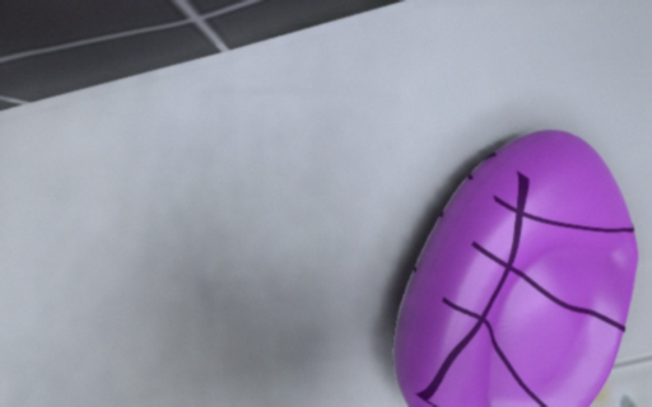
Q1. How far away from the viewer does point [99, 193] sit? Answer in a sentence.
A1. Relative to the camera, point [99, 193] sits at a depth of 0.248 meters.

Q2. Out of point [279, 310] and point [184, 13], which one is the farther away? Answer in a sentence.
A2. Of point [279, 310] and point [184, 13], the more remote from the camera is point [279, 310].

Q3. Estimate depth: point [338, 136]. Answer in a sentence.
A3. Relative to the camera, point [338, 136] sits at a depth of 0.241 meters.

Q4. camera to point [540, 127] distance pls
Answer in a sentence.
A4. Point [540, 127] lies at roughly 0.238 meters from the camera.

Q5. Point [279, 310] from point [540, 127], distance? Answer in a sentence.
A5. Measured point to point, point [279, 310] and point [540, 127] are 0.180 meters apart.

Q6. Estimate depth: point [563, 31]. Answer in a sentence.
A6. The range from the camera to point [563, 31] is 0.233 meters.

